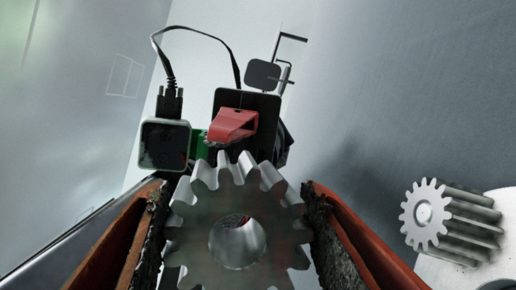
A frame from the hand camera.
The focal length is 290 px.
Forward distance along the tool axis, fingertips to the steel gear at column 453, row 203, in m?

About 0.040 metres along the axis.

sideways offset the steel gear at column 453, row 203 vs gripper
Give it in m.

Should be 0.112 metres to the right.

